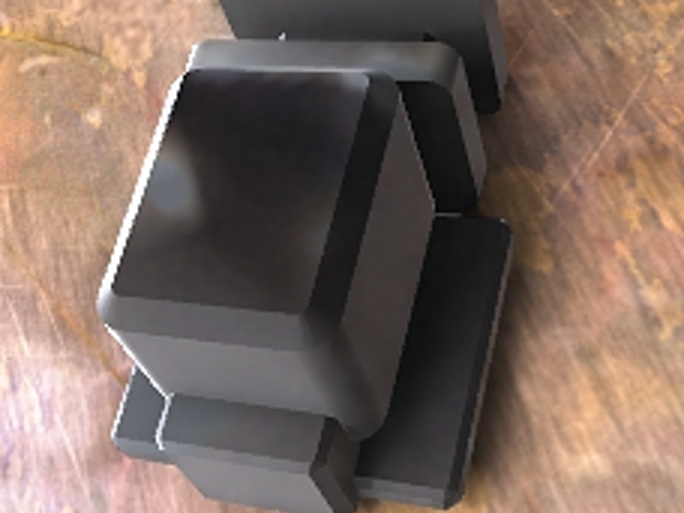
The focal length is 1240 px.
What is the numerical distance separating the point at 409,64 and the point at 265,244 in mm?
92

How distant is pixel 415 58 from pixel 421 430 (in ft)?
0.408

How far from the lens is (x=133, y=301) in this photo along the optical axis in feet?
1.207

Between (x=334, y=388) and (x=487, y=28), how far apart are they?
15.5 cm

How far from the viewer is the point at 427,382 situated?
42.8 cm

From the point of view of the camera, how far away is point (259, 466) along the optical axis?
1.283 ft

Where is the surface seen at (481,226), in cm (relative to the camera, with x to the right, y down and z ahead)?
(5.0, -1.1, 45.6)

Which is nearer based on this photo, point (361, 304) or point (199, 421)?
point (361, 304)

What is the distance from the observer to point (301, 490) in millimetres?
402

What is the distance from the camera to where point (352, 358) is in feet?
1.218

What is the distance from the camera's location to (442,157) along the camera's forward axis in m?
0.452

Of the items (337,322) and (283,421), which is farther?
(283,421)

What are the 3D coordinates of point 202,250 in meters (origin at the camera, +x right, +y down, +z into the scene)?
(-0.042, -0.002, 0.371)

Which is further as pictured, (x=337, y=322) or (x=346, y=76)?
(x=346, y=76)

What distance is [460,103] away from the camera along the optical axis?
1.412 ft

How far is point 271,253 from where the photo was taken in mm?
364

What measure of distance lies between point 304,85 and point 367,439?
121 mm
